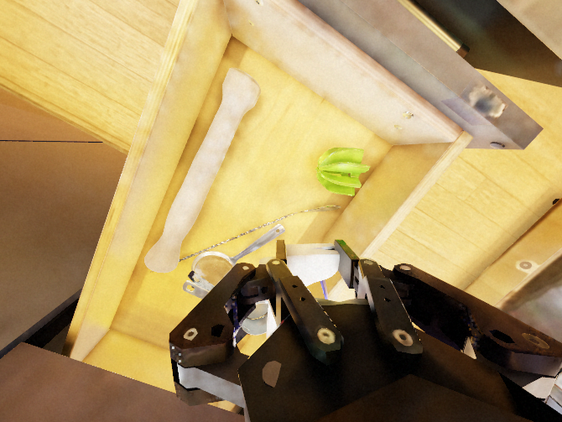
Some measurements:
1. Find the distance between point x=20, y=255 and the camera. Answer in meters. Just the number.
0.241
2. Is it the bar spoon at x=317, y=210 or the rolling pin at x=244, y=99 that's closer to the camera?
rolling pin
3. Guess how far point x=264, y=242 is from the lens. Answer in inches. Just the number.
11.5
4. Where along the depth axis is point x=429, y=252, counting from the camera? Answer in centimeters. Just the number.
108.1
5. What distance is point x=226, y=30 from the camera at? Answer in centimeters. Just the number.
19.4
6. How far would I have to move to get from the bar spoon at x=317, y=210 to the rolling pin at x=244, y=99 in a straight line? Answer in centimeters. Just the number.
17.3
